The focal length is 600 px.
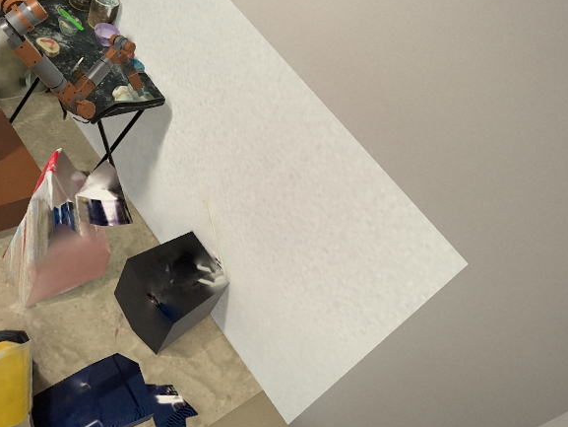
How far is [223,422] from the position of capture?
272.0cm

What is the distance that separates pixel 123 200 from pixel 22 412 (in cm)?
89.4

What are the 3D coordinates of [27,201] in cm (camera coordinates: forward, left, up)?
(272.3, 117.7, 5.4)

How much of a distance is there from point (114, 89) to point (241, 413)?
1572 millimetres

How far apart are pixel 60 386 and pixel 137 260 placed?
606 mm

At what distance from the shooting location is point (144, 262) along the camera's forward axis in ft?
8.853

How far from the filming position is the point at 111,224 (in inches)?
98.00

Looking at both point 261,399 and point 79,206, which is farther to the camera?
point 261,399

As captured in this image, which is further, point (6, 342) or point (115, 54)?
point (6, 342)

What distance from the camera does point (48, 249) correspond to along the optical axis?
2415 mm

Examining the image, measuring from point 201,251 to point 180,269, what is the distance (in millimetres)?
155

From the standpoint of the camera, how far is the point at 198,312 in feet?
9.111

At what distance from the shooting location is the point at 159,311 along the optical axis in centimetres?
258.9

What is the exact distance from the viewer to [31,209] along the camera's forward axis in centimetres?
249.2

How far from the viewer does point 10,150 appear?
282.3 cm

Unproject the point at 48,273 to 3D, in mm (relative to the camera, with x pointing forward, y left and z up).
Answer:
(2561, 1013, -258)
